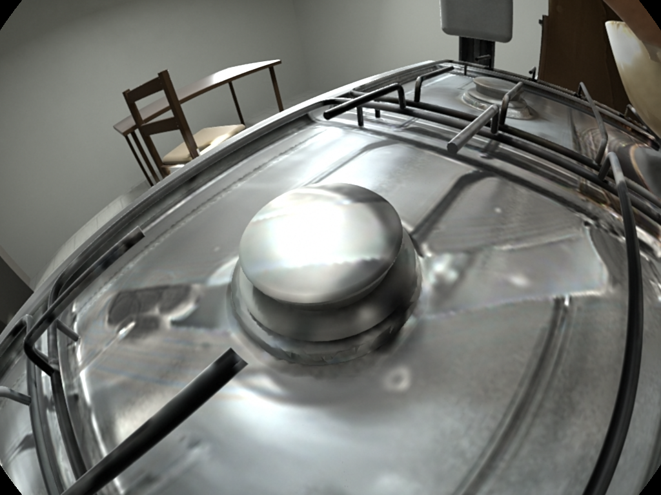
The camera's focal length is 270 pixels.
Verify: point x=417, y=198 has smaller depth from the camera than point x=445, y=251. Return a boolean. false
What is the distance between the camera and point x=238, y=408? 7 centimeters
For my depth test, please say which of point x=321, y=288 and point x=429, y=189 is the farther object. point x=429, y=189
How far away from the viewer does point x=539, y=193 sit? 11 centimeters
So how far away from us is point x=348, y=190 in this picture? 9 centimeters
